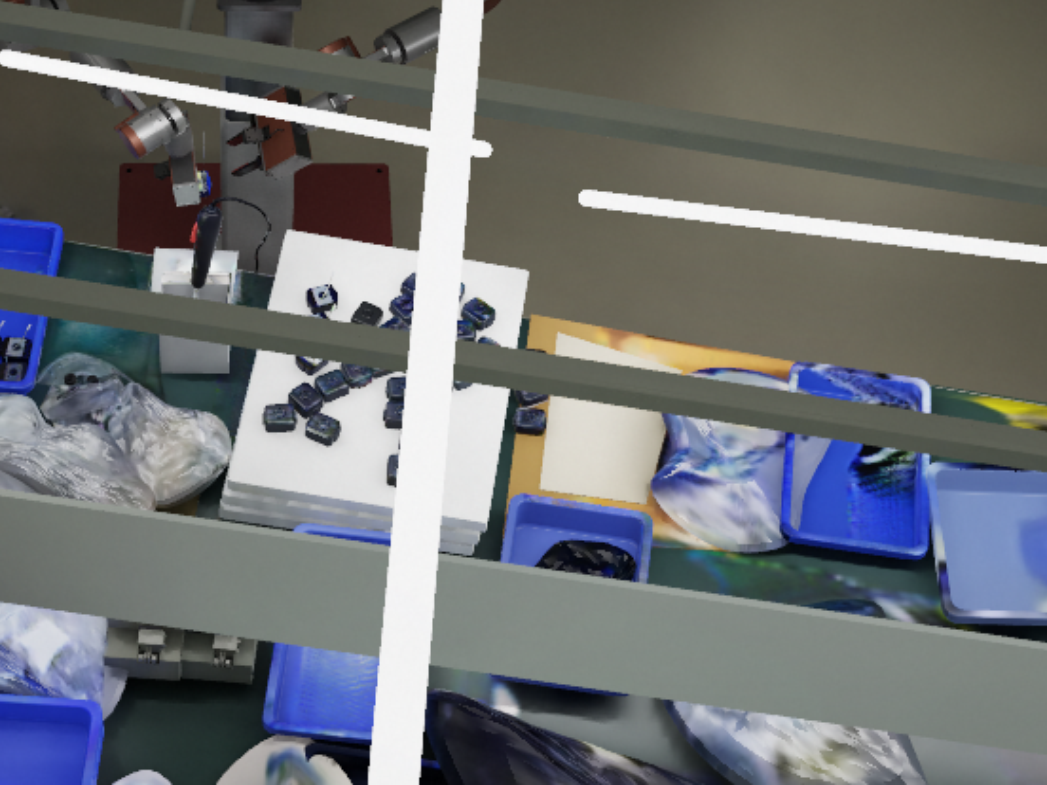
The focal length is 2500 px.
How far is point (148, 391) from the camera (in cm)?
448.9
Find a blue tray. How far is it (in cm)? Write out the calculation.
Position in the image: (852, 490)
Edges: (781, 486), (929, 507)
Apparent span = √((929 - 781)² + (507 - 486)²) = 149 px
Physical span ≈ 27.2 cm
Distance from the camera = focal length · physical span / apparent span = 2500 · 27.2 / 149 = 456.4 cm
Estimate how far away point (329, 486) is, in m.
4.37
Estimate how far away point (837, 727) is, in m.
4.22
